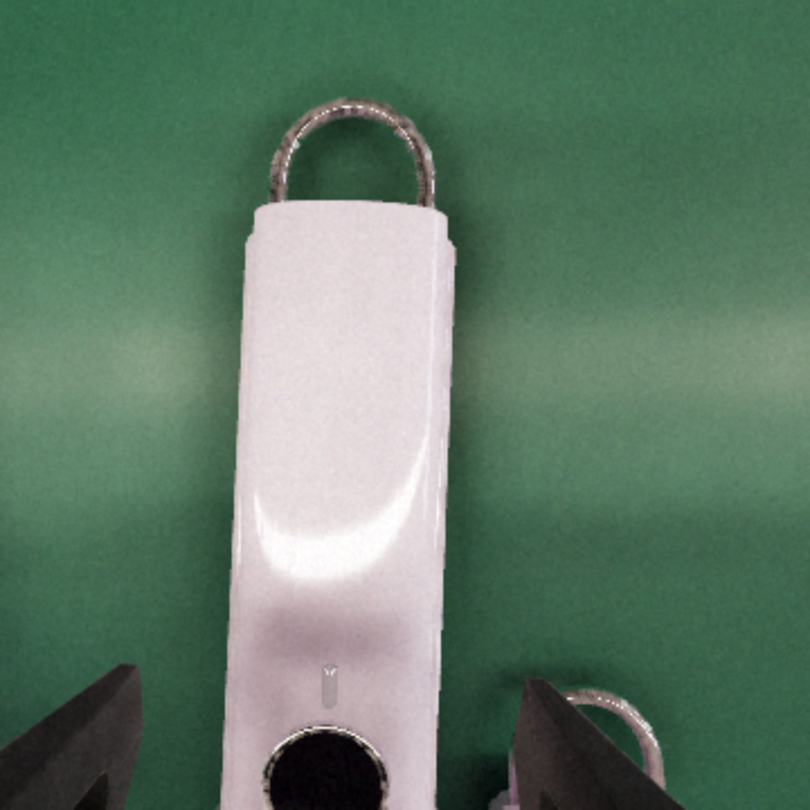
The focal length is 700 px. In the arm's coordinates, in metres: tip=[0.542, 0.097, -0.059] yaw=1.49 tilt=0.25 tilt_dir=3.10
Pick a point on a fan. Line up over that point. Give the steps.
Fan: pixel (338, 475)
Going straight down, the gripper lands at: (332, 662)
Error right in the picture ≈ -0.002 m
Error up in the picture ≈ 0.031 m
Picture right, in the arm's axes = (cos(yaw), sin(yaw)) = (cos(1.49), sin(1.49)) = (0.081, 0.997)
Picture up, in the arm's axes = (-sin(yaw), cos(yaw)) = (-0.997, 0.081)
Move = error right × picture right + error up × picture up = -0.002 × (0.081, 0.997) + 0.031 × (-0.997, 0.081) = (-0.031, 0.001) m
New position = tip + move = (0.542, 0.097) + (-0.031, 0.001) = (0.511, 0.098) m
Length of the move = √((-0.031)² + 0.001²) = 0.031 m
Lined up to begin with (within 0.02 m)? 0.031 ≥ 0.02, so no
